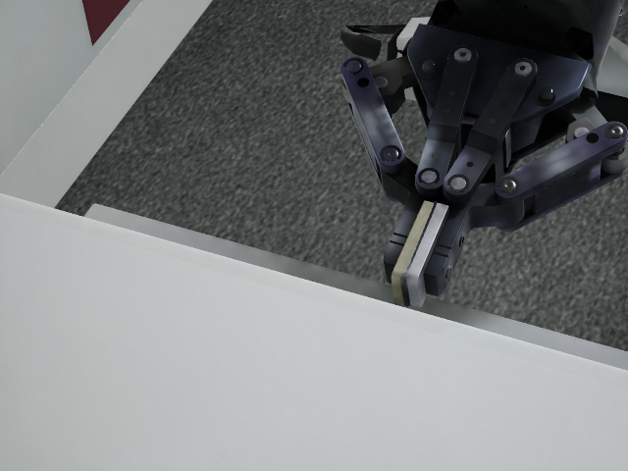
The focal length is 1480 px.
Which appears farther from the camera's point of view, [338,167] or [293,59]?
[293,59]

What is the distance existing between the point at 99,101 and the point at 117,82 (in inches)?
1.75

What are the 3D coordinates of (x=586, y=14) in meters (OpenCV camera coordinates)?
(0.110, -0.089, 0.598)

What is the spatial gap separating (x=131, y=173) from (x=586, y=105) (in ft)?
4.338

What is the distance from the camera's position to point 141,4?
6.361 feet

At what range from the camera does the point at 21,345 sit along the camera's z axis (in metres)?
0.506

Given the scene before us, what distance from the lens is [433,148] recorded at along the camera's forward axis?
58.2 centimetres

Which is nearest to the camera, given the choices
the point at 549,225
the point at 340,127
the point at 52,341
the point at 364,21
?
the point at 52,341

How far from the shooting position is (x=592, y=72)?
599mm

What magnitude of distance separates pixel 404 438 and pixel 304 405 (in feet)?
0.114

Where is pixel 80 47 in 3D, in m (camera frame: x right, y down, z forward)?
(-0.287, -0.231, 1.826)

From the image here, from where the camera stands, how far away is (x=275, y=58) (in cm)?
201.2

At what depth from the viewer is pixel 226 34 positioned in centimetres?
205.5

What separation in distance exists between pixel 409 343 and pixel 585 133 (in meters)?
0.134

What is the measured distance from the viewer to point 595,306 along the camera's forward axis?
167.0 centimetres

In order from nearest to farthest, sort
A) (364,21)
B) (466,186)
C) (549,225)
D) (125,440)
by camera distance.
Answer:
(125,440) < (466,186) < (549,225) < (364,21)

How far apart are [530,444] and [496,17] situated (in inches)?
8.39

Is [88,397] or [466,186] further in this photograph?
[466,186]

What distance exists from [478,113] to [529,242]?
117.1 cm

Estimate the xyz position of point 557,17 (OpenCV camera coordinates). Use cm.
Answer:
(9.8, -8.8, 59.5)

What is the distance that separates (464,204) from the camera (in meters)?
0.574

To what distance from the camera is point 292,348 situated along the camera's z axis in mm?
497

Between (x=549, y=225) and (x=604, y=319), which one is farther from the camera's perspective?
(x=549, y=225)
